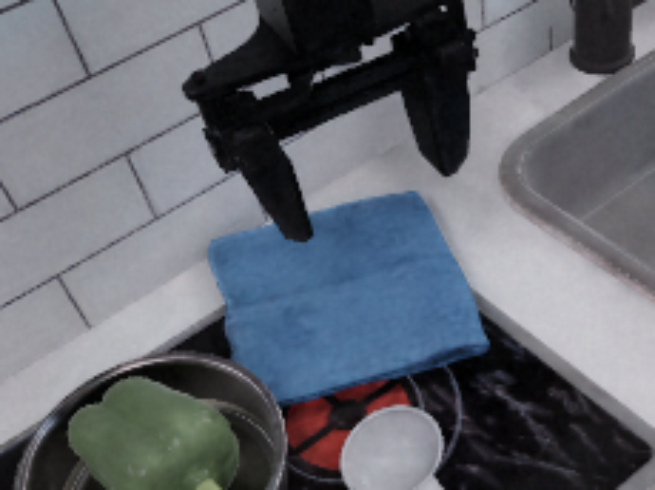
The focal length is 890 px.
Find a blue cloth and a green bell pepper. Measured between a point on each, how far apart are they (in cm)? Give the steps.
Blue cloth: at (348, 331), depth ≈ 38.1 cm
Green bell pepper: at (149, 457), depth ≈ 30.3 cm
Gap in the image plane ≈ 7.4 cm
Depth gap = 38.1 − 30.3 = 7.8 cm
Total distance = √(gap in the image plane² + depth gap²) = √(7.4² + 7.8²) = 10.8 cm
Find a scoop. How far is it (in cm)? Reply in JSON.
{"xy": [368, 462], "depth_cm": 33.7}
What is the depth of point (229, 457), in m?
0.325
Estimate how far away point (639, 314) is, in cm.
38.2
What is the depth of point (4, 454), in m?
0.369
